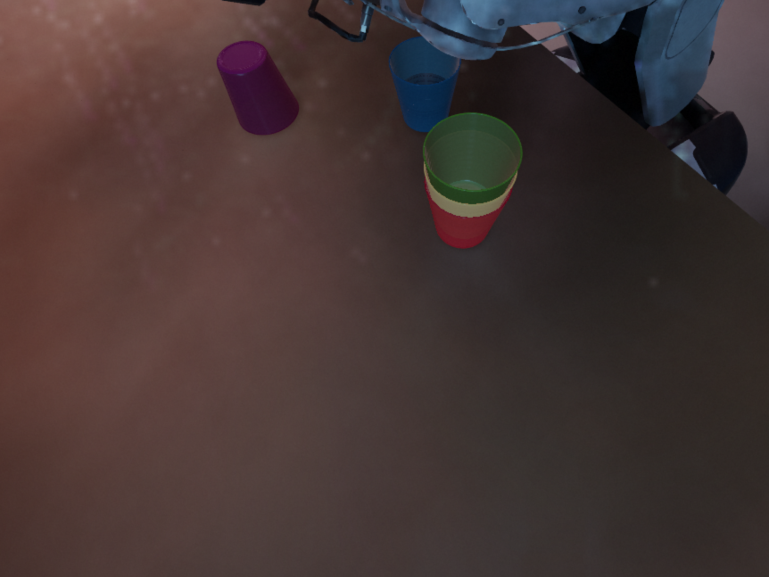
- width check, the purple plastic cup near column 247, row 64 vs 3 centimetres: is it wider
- Yes.
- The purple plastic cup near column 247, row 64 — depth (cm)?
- 42.2 centimetres or so.
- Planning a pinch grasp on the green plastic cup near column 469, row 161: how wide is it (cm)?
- Somewhere near 7.7 centimetres.
